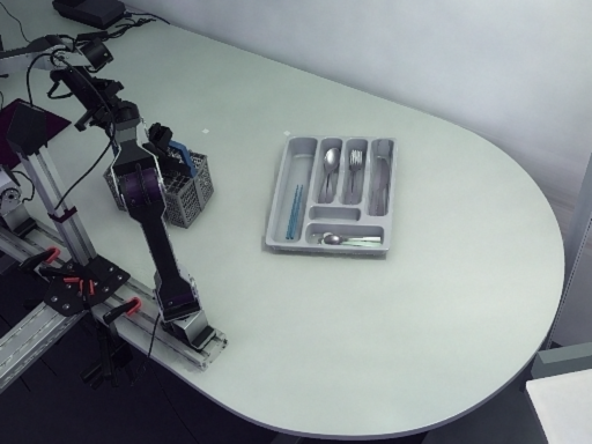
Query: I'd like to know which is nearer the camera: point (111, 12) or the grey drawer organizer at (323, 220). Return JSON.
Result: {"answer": "grey drawer organizer at (323, 220)"}
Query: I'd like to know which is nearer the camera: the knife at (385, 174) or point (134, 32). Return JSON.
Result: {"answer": "knife at (385, 174)"}
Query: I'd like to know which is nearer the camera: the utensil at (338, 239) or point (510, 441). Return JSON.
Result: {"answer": "utensil at (338, 239)"}
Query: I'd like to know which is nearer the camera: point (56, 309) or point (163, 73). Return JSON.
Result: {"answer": "point (56, 309)"}
